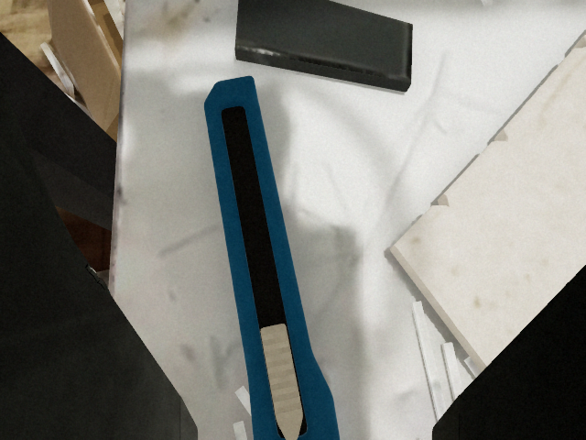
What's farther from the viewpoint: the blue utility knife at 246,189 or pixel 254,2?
pixel 254,2
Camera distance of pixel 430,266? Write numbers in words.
five inches
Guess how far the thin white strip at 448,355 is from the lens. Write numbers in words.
five inches
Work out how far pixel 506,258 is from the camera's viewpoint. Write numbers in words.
five inches
